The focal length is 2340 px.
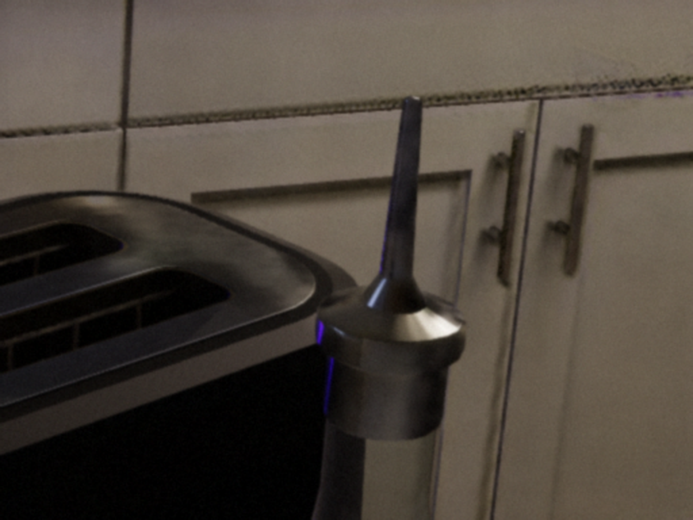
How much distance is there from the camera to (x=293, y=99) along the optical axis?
2127 millimetres

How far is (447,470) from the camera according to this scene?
93.18 inches

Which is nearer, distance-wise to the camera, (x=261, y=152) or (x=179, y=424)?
(x=179, y=424)

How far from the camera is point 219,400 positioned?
24.77 inches

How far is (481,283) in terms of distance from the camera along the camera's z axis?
229.8cm

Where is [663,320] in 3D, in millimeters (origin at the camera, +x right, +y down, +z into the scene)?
(329, 62, 2424)

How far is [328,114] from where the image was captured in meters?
2.152

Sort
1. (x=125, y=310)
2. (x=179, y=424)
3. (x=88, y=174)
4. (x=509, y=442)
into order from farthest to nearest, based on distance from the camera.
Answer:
(x=509, y=442), (x=88, y=174), (x=125, y=310), (x=179, y=424)

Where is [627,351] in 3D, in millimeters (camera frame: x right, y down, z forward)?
(290, 94, 2418)

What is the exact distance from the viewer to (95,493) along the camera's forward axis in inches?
23.68

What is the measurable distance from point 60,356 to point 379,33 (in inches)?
60.51

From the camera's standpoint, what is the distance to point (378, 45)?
2.145 m

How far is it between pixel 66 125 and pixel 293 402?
55.71 inches

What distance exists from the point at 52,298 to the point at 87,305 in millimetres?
13

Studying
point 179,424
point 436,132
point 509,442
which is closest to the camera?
point 179,424

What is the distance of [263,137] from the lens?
2129mm

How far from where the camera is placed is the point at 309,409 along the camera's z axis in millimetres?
656

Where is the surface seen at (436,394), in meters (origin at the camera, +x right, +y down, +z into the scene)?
(0.019, 0.028, 0.493)

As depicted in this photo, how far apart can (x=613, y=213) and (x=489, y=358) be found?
19.2 cm

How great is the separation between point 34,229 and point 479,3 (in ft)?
4.918

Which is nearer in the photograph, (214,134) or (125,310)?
(125,310)

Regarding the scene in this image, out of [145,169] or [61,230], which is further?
[145,169]

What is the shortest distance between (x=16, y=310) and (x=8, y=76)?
1370mm
